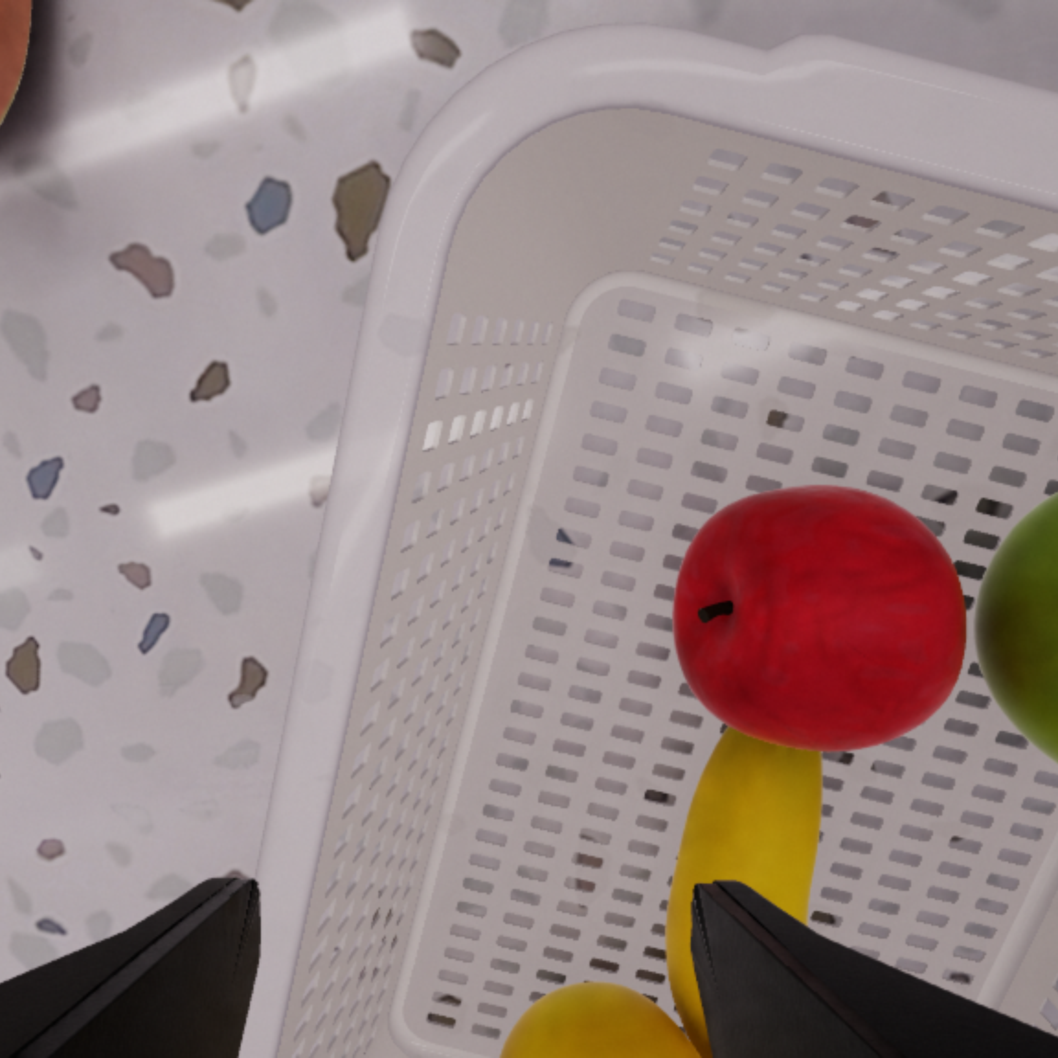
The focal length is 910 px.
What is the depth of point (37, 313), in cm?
26.6
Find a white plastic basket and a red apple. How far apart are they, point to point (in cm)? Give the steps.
White plastic basket: pixel (537, 250), depth ≈ 19.5 cm
Red apple: pixel (768, 647), depth ≈ 20.5 cm
Difference across the image ≈ 10.1 cm
Depth difference = 20.5 − 19.5 = 1.0 cm
Total distance = √(difference across the image² + depth difference²) = √(10.1² + 1.0²) = 10.1 cm
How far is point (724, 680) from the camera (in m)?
0.216
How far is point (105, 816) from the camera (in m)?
0.312
